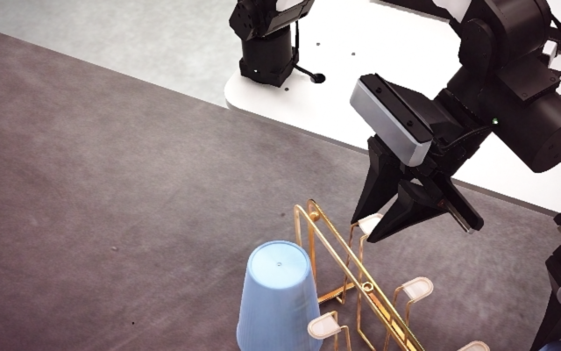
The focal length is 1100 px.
[request] Need to know the nearer one: the point at (x=530, y=106) or the point at (x=349, y=115).
[reply] the point at (x=530, y=106)
[request] Need depth of the point at (x=464, y=12) from the camera. Roughly is fine.
[reply] approximately 3 feet
[request] How much distance separates the camera from the gold wire cup rack located at (x=422, y=284)? Roughly is fine.
[reply] approximately 3 feet
[request] Tell me how far into the scene the point at (x=275, y=96) sits, measured from the camera. Roughly is fine.
[reply] approximately 4 feet
[request] For my depth test, please say which of the point at (x=178, y=15) and the point at (x=400, y=233) is the farther object.
[reply] the point at (x=178, y=15)
[request] dist the point at (x=464, y=12) to the point at (x=127, y=67)? Roughly is fine.
[reply] approximately 5 feet
